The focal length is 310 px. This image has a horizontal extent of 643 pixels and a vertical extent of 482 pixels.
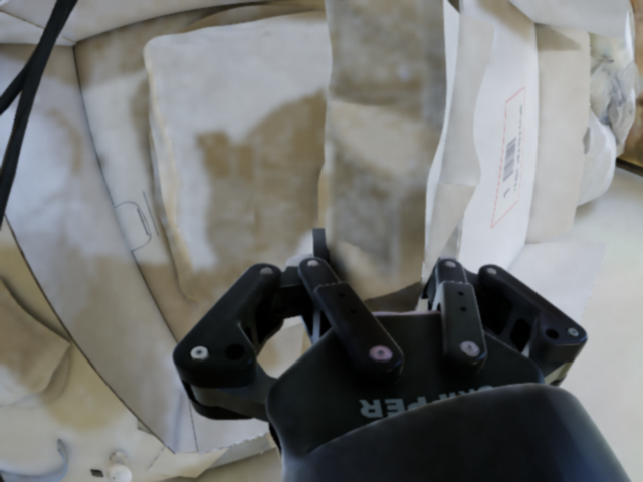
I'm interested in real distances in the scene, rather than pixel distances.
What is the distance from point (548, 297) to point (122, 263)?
1.743 feet

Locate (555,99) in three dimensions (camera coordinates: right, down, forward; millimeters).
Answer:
(372, -225, 369)

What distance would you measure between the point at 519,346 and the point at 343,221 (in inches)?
3.60

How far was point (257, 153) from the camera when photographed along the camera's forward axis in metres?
0.241

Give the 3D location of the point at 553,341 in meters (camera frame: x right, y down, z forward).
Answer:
(0.077, 0.033, 0.081)

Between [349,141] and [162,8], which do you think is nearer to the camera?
[349,141]

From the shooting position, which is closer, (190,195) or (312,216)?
(190,195)

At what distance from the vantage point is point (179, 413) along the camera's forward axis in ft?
0.954

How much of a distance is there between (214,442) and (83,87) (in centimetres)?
36.1

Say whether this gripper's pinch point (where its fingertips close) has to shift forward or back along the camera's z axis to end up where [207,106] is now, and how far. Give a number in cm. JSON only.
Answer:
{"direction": "forward", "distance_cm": 3.1}

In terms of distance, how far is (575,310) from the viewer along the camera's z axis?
13.00 inches

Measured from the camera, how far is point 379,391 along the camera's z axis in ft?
0.236

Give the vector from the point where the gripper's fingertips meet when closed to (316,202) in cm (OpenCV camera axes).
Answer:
(-2.9, -3.7, 11.1)

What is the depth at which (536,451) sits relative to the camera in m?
0.028

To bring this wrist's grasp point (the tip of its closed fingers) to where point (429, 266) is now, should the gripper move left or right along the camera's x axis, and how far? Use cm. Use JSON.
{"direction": "right", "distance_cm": 1.8}

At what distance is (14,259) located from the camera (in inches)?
9.06

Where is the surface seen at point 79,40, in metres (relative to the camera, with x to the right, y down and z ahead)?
(-0.214, -0.177, 0.180)

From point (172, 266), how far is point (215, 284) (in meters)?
0.077

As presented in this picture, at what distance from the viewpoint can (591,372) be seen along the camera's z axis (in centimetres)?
52.5

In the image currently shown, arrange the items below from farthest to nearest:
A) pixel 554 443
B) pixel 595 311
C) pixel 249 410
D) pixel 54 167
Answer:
pixel 595 311, pixel 54 167, pixel 249 410, pixel 554 443

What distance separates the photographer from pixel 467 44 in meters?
0.086

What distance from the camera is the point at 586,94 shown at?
364mm

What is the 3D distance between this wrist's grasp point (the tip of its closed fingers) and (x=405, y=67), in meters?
0.104

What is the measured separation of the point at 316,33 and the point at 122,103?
18.4 cm

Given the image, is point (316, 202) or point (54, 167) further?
point (316, 202)

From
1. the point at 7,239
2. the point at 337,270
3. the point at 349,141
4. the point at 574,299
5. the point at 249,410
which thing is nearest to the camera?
the point at 249,410

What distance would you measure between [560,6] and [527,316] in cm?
37.6
